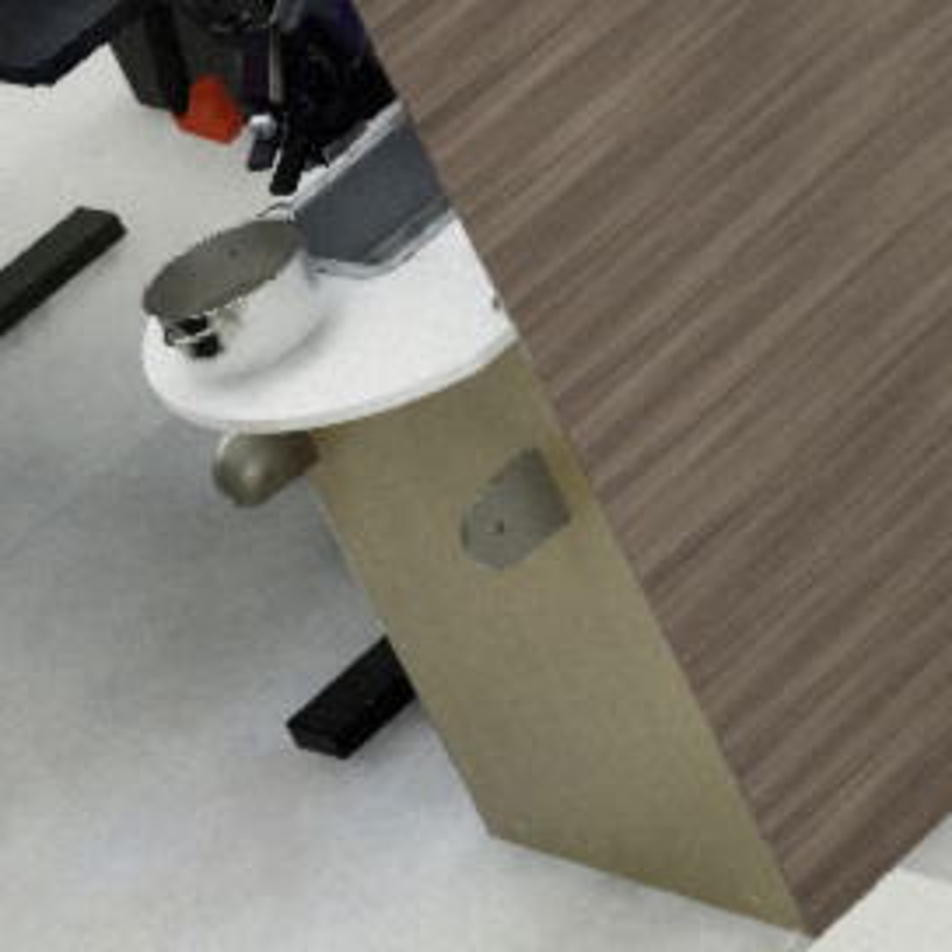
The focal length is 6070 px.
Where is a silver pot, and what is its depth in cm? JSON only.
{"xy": [236, 271], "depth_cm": 448.9}
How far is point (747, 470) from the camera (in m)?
4.42
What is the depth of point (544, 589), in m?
4.50
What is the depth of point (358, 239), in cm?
462.9
